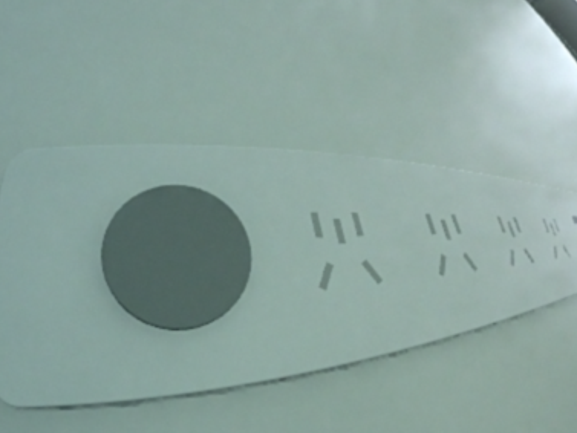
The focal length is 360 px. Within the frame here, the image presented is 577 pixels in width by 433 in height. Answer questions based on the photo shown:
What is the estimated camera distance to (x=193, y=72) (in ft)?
0.353

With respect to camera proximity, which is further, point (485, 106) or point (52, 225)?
point (485, 106)

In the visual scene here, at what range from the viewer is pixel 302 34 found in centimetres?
13.9

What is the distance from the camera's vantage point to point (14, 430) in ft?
0.161

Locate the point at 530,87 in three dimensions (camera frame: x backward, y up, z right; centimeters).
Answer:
(-23.4, 11.1, 19.1)

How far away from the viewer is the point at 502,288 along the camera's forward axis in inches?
4.26

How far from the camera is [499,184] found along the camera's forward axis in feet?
0.449

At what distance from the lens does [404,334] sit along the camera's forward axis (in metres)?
0.087

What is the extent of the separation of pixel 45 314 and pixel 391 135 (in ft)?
0.393

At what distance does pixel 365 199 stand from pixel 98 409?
0.285 ft

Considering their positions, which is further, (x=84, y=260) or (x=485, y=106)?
(x=485, y=106)

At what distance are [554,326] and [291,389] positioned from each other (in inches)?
4.66

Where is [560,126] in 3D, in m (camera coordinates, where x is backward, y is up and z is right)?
(-0.228, 0.081, 0.217)

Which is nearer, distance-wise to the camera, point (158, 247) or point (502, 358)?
point (158, 247)

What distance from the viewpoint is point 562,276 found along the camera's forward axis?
0.128 metres

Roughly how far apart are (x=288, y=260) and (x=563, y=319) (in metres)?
0.130

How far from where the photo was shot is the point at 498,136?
0.163 m
